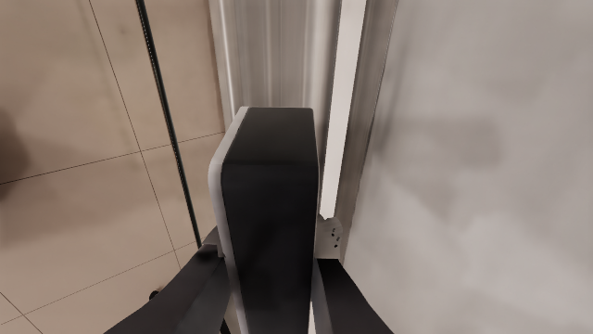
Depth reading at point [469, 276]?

~0.126 m

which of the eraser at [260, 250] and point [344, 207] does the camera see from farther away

point [344, 207]

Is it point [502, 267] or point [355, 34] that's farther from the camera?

point [355, 34]

